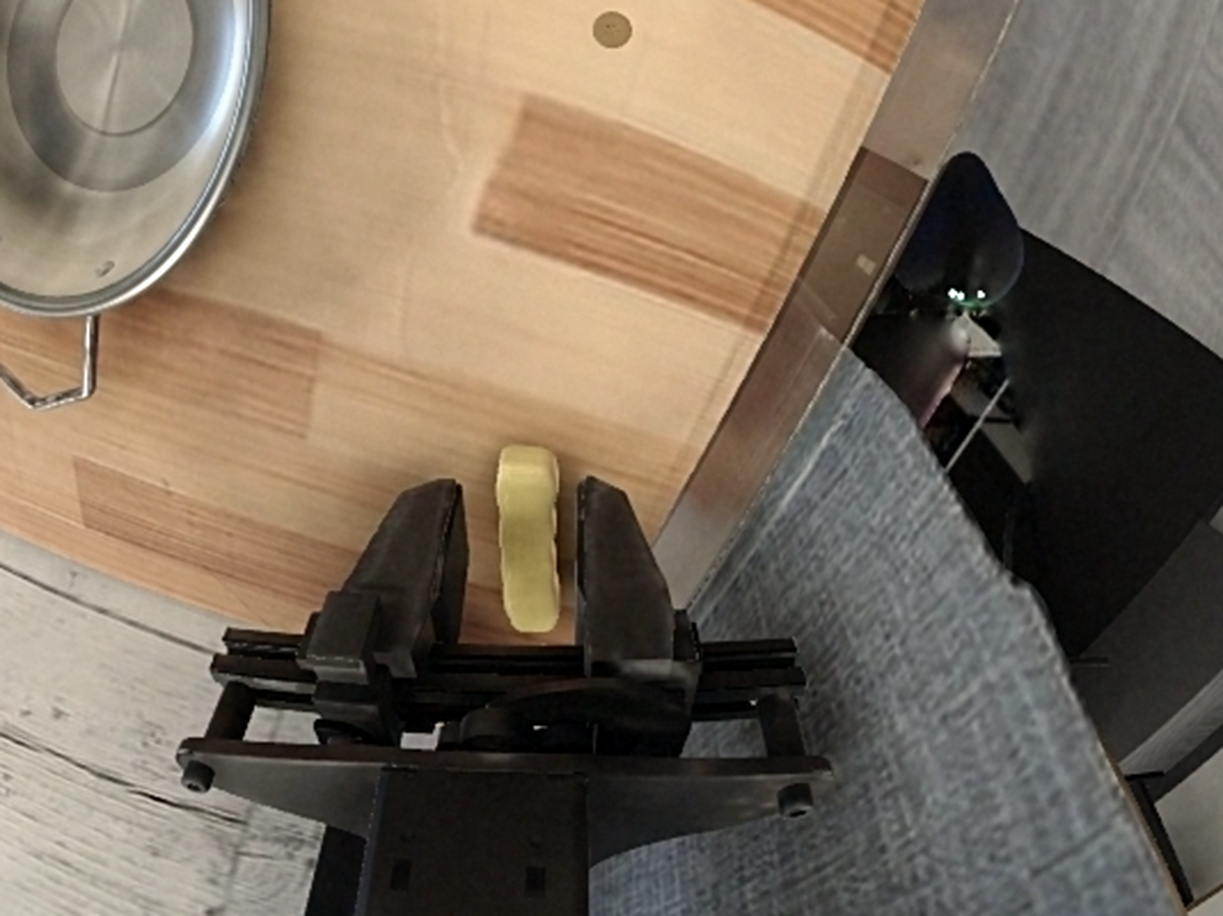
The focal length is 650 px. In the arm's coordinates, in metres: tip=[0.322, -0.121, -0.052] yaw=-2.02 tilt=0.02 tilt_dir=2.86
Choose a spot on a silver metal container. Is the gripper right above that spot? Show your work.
Silver metal container: pixel (37, 46)
Going straight down, the gripper lands at: (517, 493)
Gap right in the picture: about -0.102 m
Gap up in the picture: about 0.110 m
Picture right, in the arm's axes = (cos(yaw), sin(yaw)) = (cos(-2.02), sin(-2.02)) = (-0.434, -0.901)
Picture up, in the arm's axes = (-sin(yaw), cos(yaw)) = (0.901, -0.434)
Move = gap right * picture right + gap up * picture up = -0.102 * (-0.434, -0.901) + 0.110 * (0.901, -0.434) = (0.143, 0.044) m
Target = tip + move = (0.322, -0.121) + (0.143, 0.044) = (0.465, -0.077) m
Distance to move = sqrt(0.143^2 + 0.044^2) = 0.150 m
Lined up (within 0.02 m)? 0.150 >= 0.02, so no
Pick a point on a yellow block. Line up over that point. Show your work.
Yellow block: pixel (525, 582)
Going straight down, the gripper lands at: (517, 493)
Gap right in the picture: about 0.000 m
Gap up in the picture: about -0.029 m
Picture right, in the arm's axes = (cos(yaw), sin(yaw)) = (cos(-2.02), sin(-2.02)) = (-0.434, -0.901)
Picture up, in the arm's axes = (-sin(yaw), cos(yaw)) = (0.901, -0.434)
Move = gap right * picture right + gap up * picture up = 0.000 * (-0.434, -0.901) + (-0.029) * (0.901, -0.434) = (-0.026, 0.013) m
Target = tip + move = (0.322, -0.121) + (-0.026, 0.013) = (0.296, -0.108) m
Distance to move = sqrt((-0.026)^2 + 0.013^2) = 0.029 m
Lined up to begin with (within 0.02 m)? 0.029 >= 0.02, so no
